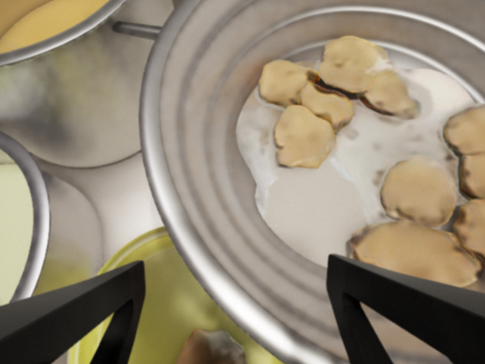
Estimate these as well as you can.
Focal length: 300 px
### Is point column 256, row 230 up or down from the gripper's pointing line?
down

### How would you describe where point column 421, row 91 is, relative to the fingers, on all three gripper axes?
right by 19.0 centimeters, up by 6.7 centimeters and forward by 20.7 centimeters

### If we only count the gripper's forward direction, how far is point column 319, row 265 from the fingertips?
11.5 centimeters

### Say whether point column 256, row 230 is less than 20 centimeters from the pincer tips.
yes

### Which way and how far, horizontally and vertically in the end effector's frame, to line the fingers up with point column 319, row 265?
right by 7.0 centimeters and down by 6.8 centimeters

